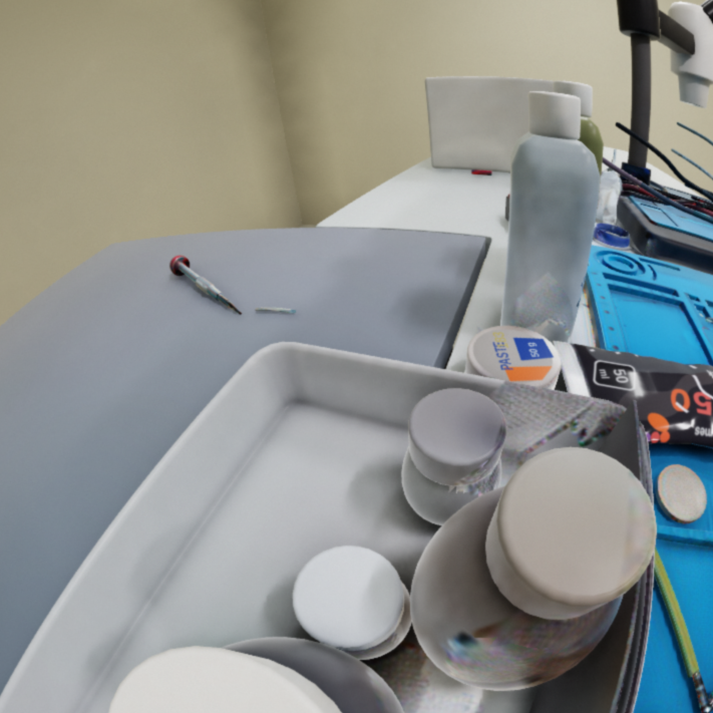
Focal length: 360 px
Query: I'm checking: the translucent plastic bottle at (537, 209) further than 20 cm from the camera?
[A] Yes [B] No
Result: [B] No
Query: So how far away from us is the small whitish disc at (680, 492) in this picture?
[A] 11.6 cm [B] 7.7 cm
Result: [B] 7.7 cm
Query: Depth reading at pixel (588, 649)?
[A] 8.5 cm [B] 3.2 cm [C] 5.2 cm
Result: [B] 3.2 cm
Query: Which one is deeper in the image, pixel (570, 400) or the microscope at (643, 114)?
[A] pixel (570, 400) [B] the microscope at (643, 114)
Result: [B] the microscope at (643, 114)
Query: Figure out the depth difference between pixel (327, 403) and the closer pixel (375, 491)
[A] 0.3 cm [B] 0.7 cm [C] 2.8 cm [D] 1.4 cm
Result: [C] 2.8 cm
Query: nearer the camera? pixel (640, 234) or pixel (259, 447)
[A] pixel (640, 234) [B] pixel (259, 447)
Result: [B] pixel (259, 447)
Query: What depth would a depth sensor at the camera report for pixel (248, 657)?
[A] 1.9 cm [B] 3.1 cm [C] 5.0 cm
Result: [B] 3.1 cm
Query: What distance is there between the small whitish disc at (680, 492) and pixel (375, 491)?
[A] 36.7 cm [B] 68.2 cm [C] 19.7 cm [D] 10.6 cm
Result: [D] 10.6 cm
